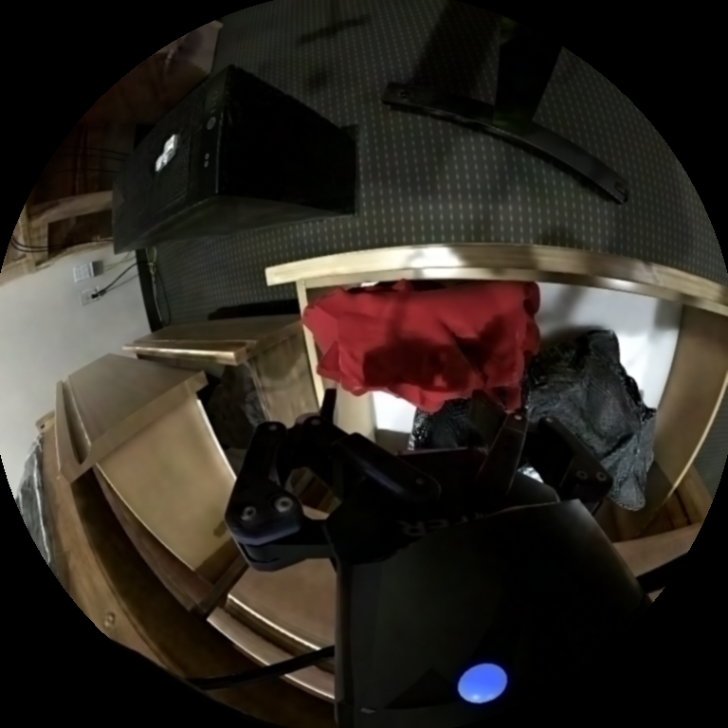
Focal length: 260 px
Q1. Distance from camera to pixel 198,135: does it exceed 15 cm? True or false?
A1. True

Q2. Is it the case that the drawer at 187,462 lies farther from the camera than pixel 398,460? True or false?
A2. True

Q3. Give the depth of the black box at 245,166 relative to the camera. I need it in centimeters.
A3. 26.5 cm

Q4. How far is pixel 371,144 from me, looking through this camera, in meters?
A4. 0.526 m

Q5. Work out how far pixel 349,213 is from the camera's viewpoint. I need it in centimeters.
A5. 58.1 cm

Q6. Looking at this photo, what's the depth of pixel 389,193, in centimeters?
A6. 57.7 cm

